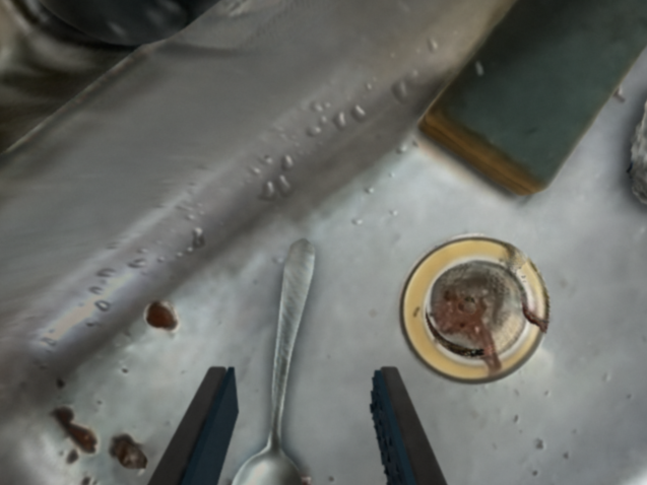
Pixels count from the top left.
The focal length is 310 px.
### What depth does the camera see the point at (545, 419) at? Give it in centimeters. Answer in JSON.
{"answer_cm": 19}

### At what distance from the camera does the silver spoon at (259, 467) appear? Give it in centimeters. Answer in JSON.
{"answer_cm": 18}

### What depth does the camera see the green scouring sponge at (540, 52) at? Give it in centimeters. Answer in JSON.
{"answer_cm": 18}

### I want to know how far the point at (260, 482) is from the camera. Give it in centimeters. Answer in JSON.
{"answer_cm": 18}

